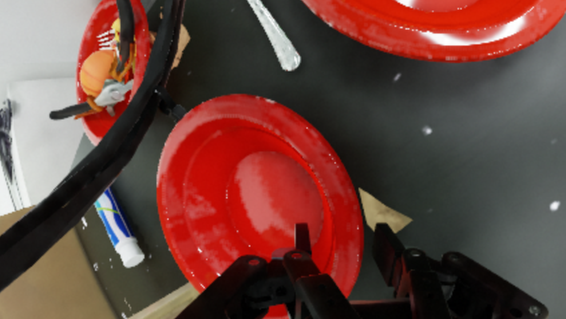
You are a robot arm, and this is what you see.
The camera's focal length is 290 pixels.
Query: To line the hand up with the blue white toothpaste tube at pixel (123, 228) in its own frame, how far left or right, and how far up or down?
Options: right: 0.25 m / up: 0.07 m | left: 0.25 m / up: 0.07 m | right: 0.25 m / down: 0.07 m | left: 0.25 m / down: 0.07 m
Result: left: 0.25 m / down: 0.07 m
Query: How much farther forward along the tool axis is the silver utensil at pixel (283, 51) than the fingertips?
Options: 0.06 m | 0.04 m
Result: 0.06 m
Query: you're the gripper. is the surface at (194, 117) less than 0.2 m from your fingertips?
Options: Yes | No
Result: Yes
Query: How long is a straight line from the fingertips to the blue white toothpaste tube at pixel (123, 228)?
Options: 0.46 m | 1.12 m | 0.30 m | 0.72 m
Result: 0.30 m
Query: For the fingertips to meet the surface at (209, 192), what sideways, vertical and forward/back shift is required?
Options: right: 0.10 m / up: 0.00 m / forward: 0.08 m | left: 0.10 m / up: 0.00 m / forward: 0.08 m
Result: left: 0.10 m / up: 0.00 m / forward: 0.08 m
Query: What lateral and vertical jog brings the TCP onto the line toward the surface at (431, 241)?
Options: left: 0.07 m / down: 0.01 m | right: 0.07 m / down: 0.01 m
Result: right: 0.07 m / down: 0.01 m
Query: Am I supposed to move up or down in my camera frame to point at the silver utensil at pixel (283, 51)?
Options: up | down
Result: up
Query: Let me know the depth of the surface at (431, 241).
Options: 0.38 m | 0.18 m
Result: 0.18 m
